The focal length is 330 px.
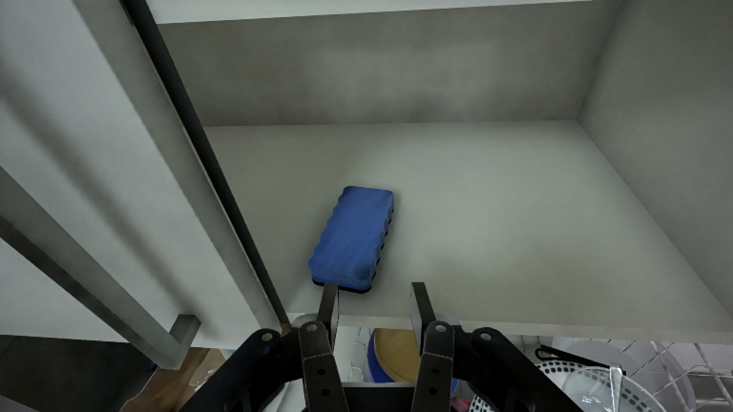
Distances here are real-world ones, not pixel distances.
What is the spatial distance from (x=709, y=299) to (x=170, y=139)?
365mm

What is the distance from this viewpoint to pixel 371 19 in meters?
0.381

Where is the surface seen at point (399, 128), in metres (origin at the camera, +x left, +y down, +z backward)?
(-0.046, -0.108, -0.456)

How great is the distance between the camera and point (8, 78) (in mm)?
115

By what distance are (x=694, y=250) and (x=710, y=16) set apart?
180mm

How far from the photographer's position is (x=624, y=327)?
0.232 meters

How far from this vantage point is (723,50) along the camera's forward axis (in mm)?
239

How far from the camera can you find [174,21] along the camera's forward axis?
119 mm

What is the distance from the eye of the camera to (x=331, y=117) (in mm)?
470

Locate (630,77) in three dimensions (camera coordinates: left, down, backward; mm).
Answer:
(-270, -131, -336)

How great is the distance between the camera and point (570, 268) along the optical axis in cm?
27.1

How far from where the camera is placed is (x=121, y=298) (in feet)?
0.547

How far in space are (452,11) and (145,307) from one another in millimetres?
407

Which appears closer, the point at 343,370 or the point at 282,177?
the point at 282,177

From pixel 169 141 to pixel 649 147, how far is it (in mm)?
390

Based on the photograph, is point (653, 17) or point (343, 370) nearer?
point (653, 17)

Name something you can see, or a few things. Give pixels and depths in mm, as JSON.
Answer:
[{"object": "blue board eraser", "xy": [372, 209], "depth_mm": 306}, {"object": "white wire dish rack", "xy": [652, 343], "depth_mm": 614}, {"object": "spoon", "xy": [617, 383], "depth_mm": 508}]

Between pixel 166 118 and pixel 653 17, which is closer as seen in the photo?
pixel 166 118
